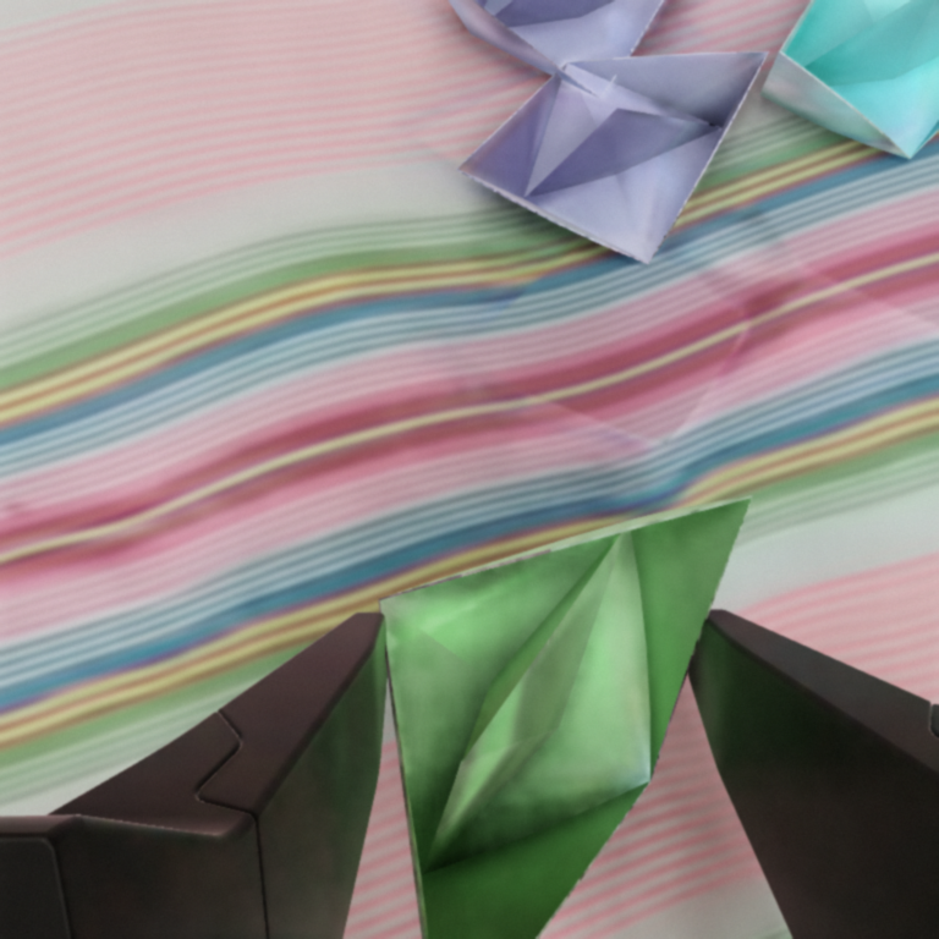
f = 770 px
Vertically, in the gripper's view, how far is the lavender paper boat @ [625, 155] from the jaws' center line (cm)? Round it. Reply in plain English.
From the hand camera's perspective, the lavender paper boat @ [625, 155] is offset from the gripper centerline by 7 centimeters up.
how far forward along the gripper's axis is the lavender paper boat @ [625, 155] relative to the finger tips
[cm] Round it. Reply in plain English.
Along where the gripper points, the separation between its tips and the lavender paper boat @ [625, 155] is 9 centimeters.
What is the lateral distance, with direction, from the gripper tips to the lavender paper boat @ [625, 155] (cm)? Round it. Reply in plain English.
Laterally, the lavender paper boat @ [625, 155] lies away from the gripper tips by 3 centimeters to the right.
